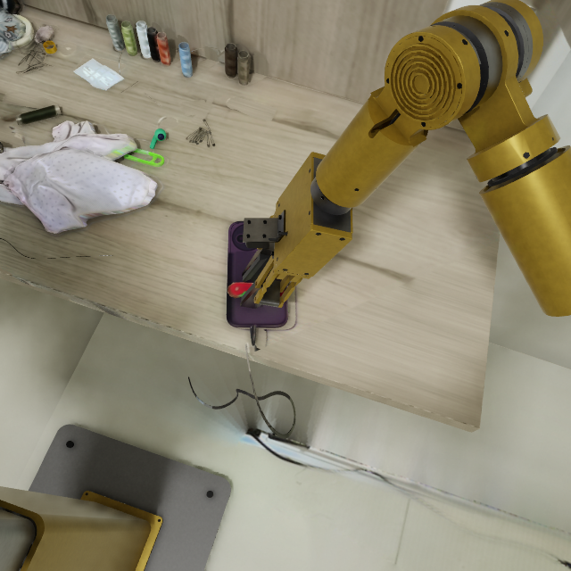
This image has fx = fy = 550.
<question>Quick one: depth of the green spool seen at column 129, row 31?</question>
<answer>832 millimetres.</answer>
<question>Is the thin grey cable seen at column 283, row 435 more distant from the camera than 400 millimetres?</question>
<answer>Yes.</answer>
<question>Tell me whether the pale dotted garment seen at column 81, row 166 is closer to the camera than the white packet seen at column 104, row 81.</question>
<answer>Yes.</answer>
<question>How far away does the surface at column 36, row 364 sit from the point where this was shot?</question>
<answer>1435 millimetres.</answer>
